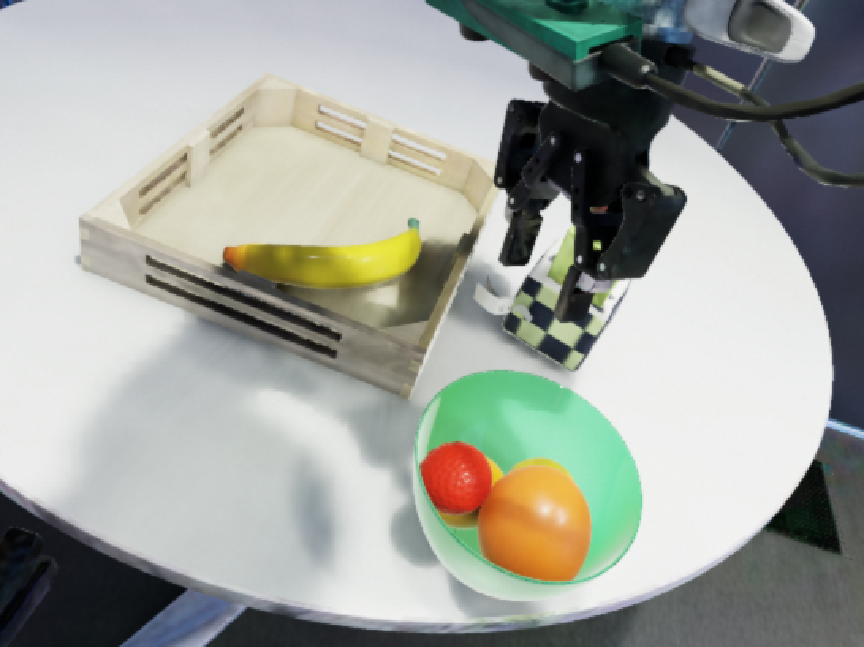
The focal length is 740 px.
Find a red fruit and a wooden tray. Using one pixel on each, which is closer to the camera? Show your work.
Red fruit: at (453, 475), depth ≈ 43.4 cm
Wooden tray: at (171, 231), depth ≈ 64.2 cm
Compare the depths: 43.4 < 64.2
Closer: red fruit
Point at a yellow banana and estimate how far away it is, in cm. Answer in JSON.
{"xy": [263, 261], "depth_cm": 60.9}
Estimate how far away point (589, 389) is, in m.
0.652
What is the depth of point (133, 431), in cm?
49.8
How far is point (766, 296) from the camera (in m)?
0.848
